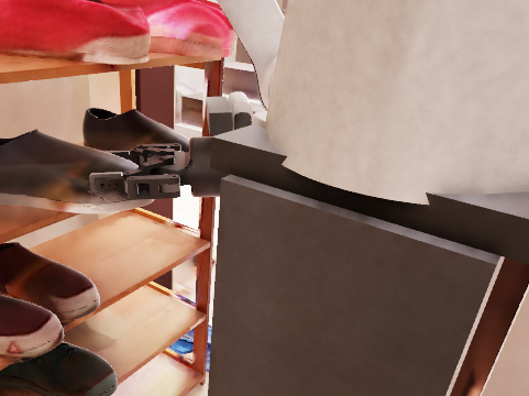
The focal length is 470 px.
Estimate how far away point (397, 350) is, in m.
0.232
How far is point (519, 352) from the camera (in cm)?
75.1
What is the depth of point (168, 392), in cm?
109.6
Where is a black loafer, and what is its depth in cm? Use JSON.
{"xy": [21, 172], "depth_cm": 55.4}
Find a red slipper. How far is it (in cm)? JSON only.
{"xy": [48, 31], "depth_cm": 60.0}
